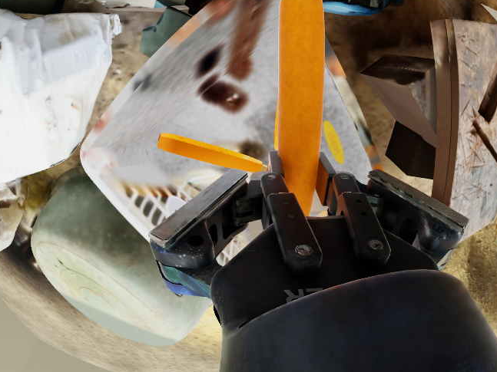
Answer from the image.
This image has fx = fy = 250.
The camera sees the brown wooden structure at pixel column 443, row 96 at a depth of 24.0 cm.
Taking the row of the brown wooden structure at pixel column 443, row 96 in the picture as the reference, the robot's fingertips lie below it.
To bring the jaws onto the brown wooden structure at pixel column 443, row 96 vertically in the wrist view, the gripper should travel 4.8 cm up.
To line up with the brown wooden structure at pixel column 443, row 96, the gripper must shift right.
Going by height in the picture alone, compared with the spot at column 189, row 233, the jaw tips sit higher.
